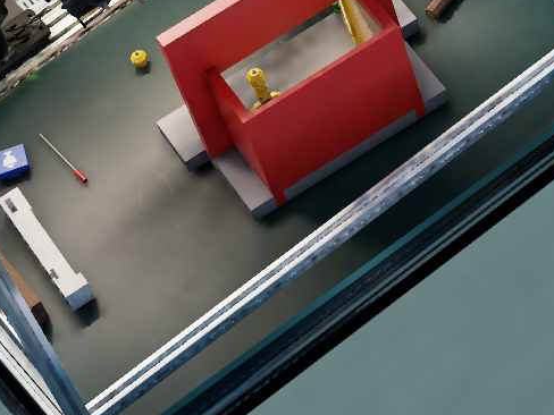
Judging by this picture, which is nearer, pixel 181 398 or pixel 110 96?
pixel 181 398

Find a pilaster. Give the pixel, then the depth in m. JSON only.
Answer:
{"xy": [21, 208], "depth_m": 4.558}

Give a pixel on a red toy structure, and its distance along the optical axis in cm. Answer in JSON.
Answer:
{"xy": [364, 99], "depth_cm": 442.1}

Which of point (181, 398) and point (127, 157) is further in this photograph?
point (127, 157)

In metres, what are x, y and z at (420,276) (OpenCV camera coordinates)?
(0.223, 0.107, 4.459)

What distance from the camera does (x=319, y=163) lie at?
447.3 centimetres

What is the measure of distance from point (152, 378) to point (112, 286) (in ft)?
0.850

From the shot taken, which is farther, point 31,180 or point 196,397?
point 31,180

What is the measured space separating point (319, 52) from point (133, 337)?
566mm

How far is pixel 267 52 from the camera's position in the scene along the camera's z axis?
4.672 m

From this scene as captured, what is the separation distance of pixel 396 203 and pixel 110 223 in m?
0.463

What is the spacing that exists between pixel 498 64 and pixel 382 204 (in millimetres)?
349

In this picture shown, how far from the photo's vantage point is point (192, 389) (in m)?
4.344

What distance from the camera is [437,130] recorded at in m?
4.506

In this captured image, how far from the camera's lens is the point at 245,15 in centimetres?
434.5

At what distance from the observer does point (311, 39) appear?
462.7 centimetres

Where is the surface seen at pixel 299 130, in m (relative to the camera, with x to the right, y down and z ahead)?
(0.034, -0.117, 4.391)

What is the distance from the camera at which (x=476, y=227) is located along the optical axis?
4485 millimetres

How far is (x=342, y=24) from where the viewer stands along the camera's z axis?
4.629 m
